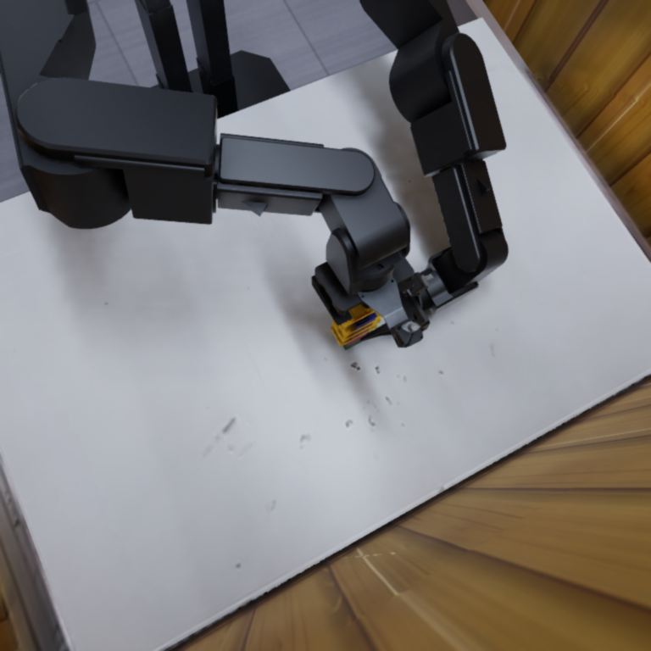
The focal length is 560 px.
- Camera distance of pixel [175, 334], in m? Just the number.
= 0.891
- Is pixel [107, 197] nearer the camera than pixel [177, 72], or is it the reverse?
= pixel [107, 197]
- Compute the norm of the vector from pixel [294, 256] to pixel [79, 404]. In m, please. Just the number.
= 0.406
- Tell me the distance between the camera and pixel [73, 510]. In m, please. Just the number.
= 0.810
- What depth would a depth sensor at the camera report for pixel [79, 404], in m? Just the number.
= 0.850
